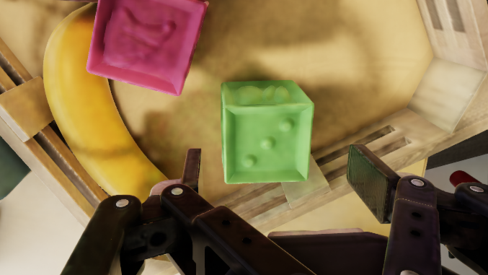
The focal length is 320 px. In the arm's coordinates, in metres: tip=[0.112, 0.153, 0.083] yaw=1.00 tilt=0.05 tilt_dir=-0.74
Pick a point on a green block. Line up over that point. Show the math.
Green block: at (278, 108)
Going straight down, the gripper lands at: (266, 140)
Offset right in the image ~ 0.007 m
Offset up in the image ~ 0.021 m
Image right, in the arm's axes = (cos(yaw), sin(yaw)) = (cos(1.00), sin(1.00)) = (0.540, 0.841)
Image up, in the arm's axes = (-sin(yaw), cos(yaw)) = (-0.841, 0.540)
Move = offset right * image right + offset up * image up = 0.007 * (0.540, 0.841) + 0.021 * (-0.841, 0.540) = (-0.014, 0.017) m
New position = tip + move = (0.112, 0.153) + (-0.014, 0.017) = (0.098, 0.170) m
Length of the move = sqrt((-0.014)**2 + 0.017**2) = 0.022 m
Lined up to begin with (within 0.02 m)? 0.022 >= 0.02, so no
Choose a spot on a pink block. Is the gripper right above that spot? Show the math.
Pink block: at (157, 34)
Going straight down, the gripper lands at: (266, 140)
Offset right in the image ~ -0.060 m
Offset up in the image ~ 0.065 m
Image right, in the arm's axes = (cos(yaw), sin(yaw)) = (cos(1.00), sin(1.00)) = (0.540, 0.841)
Image up, in the arm's axes = (-sin(yaw), cos(yaw)) = (-0.841, 0.540)
Move = offset right * image right + offset up * image up = -0.060 * (0.540, 0.841) + 0.065 * (-0.841, 0.540) = (-0.087, -0.015) m
New position = tip + move = (0.112, 0.153) + (-0.087, -0.015) = (0.025, 0.138) m
Length of the move = sqrt((-0.087)**2 + (-0.015)**2) = 0.088 m
Lined up (within 0.02 m)? 0.088 >= 0.02, so no
